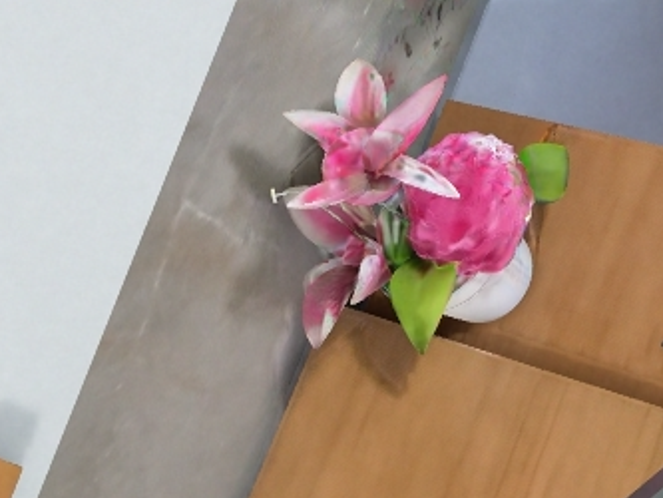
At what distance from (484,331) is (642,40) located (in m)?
0.363

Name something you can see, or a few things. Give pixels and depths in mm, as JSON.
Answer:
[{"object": "flower pot", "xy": [452, 263], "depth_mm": 1404}]

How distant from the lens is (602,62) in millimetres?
1728

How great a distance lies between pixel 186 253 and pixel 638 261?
0.873ft

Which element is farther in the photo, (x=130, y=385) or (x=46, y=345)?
(x=130, y=385)

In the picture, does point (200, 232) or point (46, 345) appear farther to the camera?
point (200, 232)

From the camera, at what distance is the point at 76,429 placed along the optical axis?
1399 mm

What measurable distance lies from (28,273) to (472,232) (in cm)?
55.9

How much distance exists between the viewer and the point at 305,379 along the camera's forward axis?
152.4 cm

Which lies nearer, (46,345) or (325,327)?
(46,345)

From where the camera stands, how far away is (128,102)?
2.928 feet

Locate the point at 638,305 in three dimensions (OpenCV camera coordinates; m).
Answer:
(0.180, 0.033, 1.436)

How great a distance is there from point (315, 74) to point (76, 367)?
24.36 inches

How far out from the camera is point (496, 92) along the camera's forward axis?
5.365 ft

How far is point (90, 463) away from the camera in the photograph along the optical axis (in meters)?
1.414

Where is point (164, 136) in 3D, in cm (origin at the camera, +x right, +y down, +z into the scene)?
(-6.2, -4.2, 91.1)

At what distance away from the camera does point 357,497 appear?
147.4 cm

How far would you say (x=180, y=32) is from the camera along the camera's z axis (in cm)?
90.6
